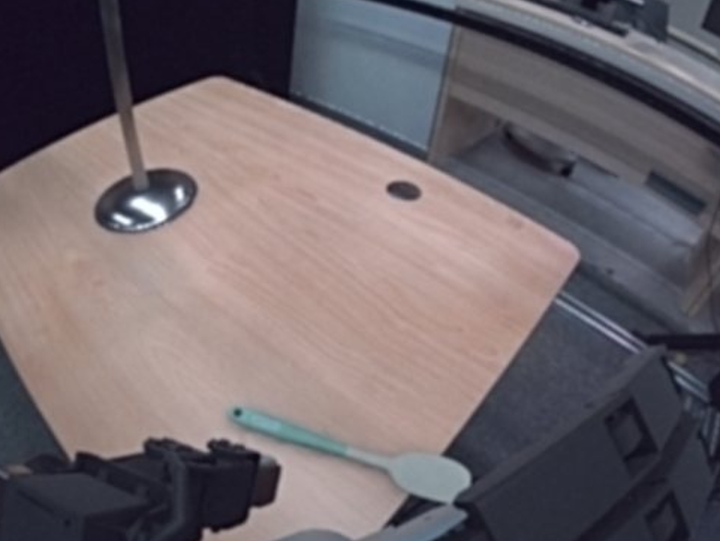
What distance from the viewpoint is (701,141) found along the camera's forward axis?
1.085 meters

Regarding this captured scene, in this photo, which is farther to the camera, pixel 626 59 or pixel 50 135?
pixel 50 135

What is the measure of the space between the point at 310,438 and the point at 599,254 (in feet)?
5.081

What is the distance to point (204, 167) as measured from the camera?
63.8 centimetres

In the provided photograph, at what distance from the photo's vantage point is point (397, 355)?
1.404ft

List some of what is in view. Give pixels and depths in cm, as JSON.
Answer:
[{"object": "utensil stand", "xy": [127, 209], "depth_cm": 53.4}, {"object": "teal handled spatula", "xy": [446, 472], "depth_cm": 34.1}]

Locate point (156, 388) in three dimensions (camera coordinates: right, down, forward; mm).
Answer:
(-183, 101, 377)

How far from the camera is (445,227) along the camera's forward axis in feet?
1.902

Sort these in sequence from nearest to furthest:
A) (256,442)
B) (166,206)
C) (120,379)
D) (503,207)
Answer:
(256,442) → (120,379) → (166,206) → (503,207)

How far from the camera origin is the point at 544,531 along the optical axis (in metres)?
0.076

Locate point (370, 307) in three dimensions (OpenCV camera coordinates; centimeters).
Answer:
(1.1, 3.8, 46.9)

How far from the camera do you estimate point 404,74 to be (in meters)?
1.703

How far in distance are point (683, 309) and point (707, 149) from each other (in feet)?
1.949

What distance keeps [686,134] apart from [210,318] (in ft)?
4.536

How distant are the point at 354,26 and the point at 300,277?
1.597 meters

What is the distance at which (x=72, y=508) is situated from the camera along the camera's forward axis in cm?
7.0

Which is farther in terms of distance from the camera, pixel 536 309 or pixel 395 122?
pixel 395 122

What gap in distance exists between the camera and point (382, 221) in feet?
1.888
